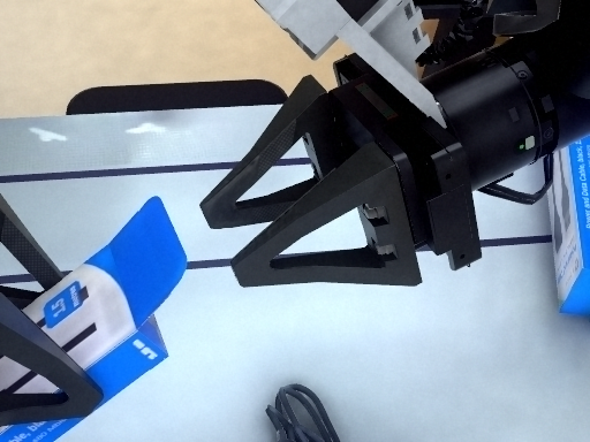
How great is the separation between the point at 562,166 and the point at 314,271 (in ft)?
0.959

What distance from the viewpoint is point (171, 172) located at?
600 millimetres

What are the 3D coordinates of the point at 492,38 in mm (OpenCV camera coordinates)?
(186, -172, 762)

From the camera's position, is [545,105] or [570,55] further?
[545,105]

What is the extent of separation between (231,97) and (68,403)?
741 millimetres

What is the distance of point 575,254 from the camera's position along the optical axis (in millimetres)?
525

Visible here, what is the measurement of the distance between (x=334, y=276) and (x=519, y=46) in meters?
0.132

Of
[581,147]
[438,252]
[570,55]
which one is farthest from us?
[581,147]

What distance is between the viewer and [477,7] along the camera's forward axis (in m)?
0.349

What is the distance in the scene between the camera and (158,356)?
34.0 centimetres

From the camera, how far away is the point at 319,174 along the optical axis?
1.294 ft

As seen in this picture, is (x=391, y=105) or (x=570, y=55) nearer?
(x=570, y=55)

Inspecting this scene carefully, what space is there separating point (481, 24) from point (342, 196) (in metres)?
0.481

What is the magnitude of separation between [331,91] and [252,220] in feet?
0.235

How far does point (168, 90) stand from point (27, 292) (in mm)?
681

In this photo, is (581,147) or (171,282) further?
(581,147)

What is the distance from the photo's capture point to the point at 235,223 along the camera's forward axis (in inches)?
15.03

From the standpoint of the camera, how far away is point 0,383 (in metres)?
0.351

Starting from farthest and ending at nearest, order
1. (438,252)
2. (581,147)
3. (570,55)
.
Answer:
(581,147), (438,252), (570,55)

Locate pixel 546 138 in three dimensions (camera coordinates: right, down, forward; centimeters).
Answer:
(11.1, -3.6, 35.7)

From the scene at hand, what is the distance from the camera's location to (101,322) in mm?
342

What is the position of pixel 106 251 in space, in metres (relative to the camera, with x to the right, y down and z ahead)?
(-0.087, 0.014, 0.372)

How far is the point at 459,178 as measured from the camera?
320 millimetres
